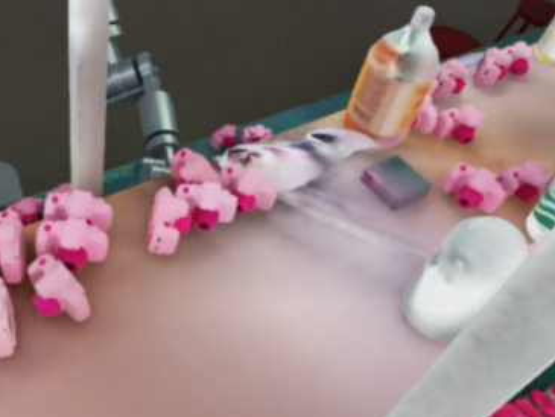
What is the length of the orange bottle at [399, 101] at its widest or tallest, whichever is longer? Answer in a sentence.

The span of the orange bottle at [399, 101] along its longest direction is 150 millimeters.

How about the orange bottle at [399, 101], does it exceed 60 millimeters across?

Yes.

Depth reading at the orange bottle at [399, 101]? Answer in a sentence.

The orange bottle at [399, 101] appears at a camera distance of 861 millimeters.

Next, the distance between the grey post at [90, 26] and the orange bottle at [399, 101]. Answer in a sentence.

The straight-line distance between the grey post at [90, 26] and the orange bottle at [399, 101] is 481 millimeters.

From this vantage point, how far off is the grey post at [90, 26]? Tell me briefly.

The depth of the grey post at [90, 26] is 596 millimeters.

